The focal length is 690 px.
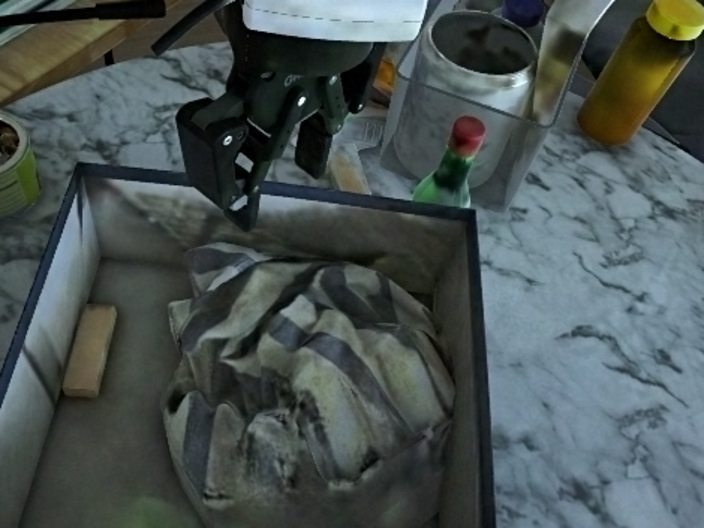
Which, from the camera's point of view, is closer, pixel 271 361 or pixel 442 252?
pixel 271 361

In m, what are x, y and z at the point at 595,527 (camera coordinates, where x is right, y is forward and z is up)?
(0.185, 0.537, -0.201)

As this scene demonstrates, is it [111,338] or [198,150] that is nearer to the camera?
[198,150]

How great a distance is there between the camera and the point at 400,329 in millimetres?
512

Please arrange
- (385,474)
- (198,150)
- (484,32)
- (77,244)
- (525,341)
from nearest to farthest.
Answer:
(198,150) < (385,474) < (77,244) < (525,341) < (484,32)

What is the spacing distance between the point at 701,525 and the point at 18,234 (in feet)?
2.024

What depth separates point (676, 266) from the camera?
698mm

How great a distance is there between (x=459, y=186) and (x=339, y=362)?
170 mm

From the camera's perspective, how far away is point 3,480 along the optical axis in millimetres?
436

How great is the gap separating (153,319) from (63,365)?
0.080 metres

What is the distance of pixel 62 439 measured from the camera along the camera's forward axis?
0.511 metres

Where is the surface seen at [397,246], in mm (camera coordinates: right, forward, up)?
(38, 576, 15)

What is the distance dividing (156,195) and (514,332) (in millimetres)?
332

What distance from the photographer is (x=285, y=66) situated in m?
0.310

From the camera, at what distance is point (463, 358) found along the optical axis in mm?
512

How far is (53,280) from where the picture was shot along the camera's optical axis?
48.4cm

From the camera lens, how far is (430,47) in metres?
0.620
